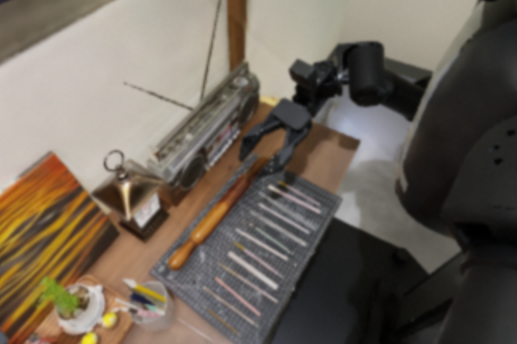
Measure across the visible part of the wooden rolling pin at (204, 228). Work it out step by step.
Physical span ≈ 39.3 cm
Opposite edges: (171, 269), (264, 157)
Span in the image = √((264 − 171)² + (269 − 157)²) = 146 px
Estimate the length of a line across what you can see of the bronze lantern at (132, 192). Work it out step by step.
Physical span ≈ 12.2 cm
Opposite edges: (117, 215), (148, 169)
Span in the image = √((148 − 117)² + (215 − 169)²) = 55 px
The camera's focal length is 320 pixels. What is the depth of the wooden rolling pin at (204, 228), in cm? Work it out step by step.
Depth = focal length × physical span / span in the image = 320 × 39.3 / 146 = 86.1 cm
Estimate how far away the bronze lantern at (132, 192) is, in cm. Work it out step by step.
Depth = focal length × physical span / span in the image = 320 × 12.2 / 55 = 71.0 cm
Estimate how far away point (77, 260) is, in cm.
73.2
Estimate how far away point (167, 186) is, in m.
0.803
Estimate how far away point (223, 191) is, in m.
0.906
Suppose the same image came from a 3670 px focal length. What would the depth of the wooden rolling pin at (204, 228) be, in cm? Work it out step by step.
Depth = focal length × physical span / span in the image = 3670 × 39.3 / 146 = 987.9 cm
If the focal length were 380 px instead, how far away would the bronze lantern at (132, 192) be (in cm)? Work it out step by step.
Depth = focal length × physical span / span in the image = 380 × 12.2 / 55 = 84.3 cm
